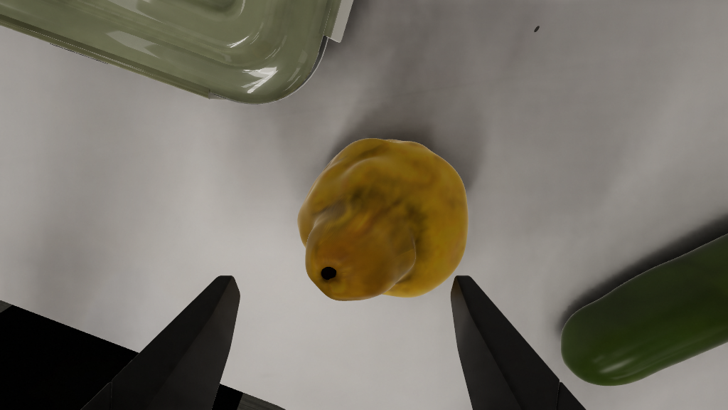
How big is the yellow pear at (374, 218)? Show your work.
True size ≈ 6.7 cm
Endpoints: (297, 223), (468, 213)
Size in pixels = √((468 - 297)² + (223 - 213)²) = 171 px
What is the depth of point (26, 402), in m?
0.330
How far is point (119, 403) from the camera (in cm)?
6.2
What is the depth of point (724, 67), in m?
0.151
